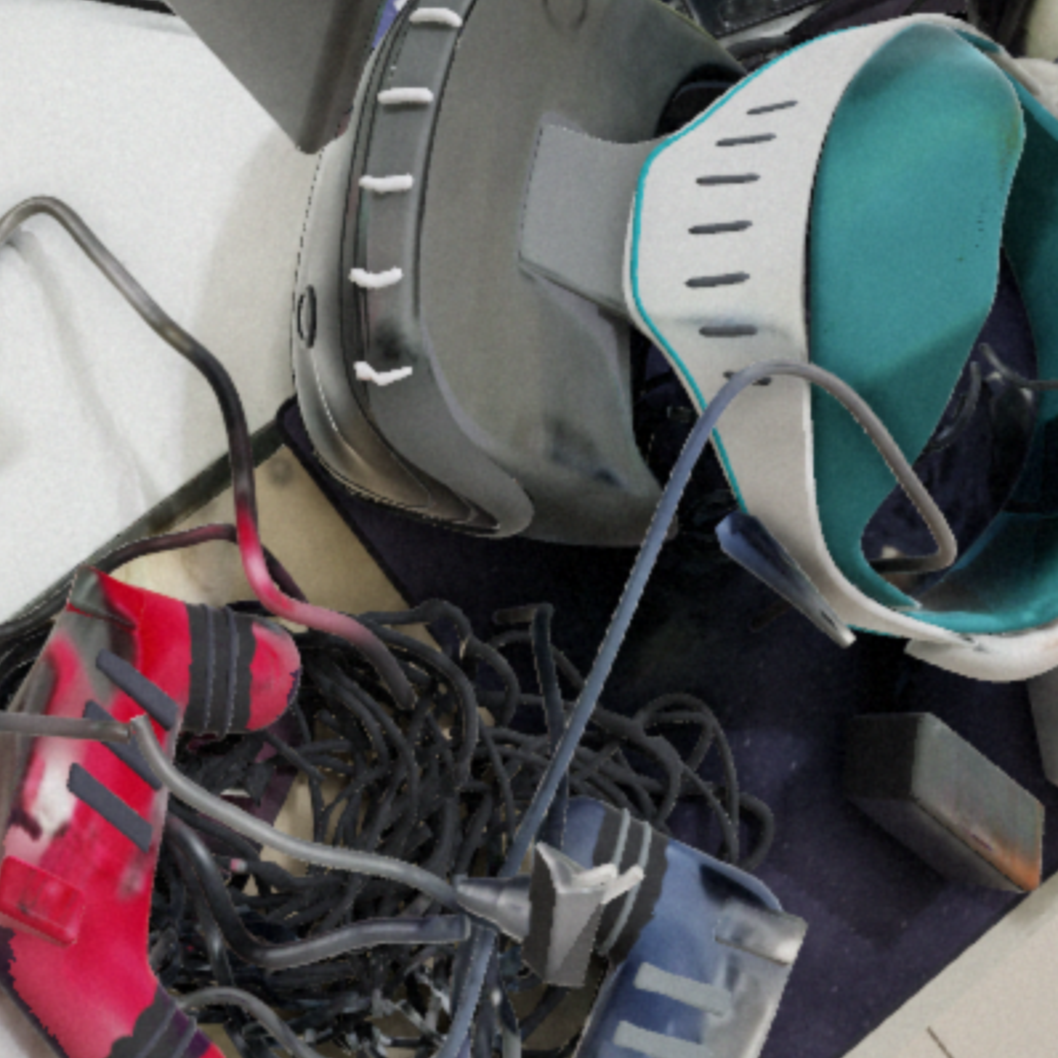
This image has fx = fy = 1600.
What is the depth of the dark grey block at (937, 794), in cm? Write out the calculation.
Physical size ~ 8.3 cm
Edge pixels: (848, 722), (1038, 877)
Size in pixels = sqrt((1038 - 848)**2 + (877 - 722)**2) = 245 px
Distance = focal length * physical size / size in pixels = 1600 * 8.3 / 245 = 54.2 cm
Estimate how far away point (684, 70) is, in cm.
54.8
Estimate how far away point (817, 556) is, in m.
0.493
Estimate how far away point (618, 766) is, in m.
0.568
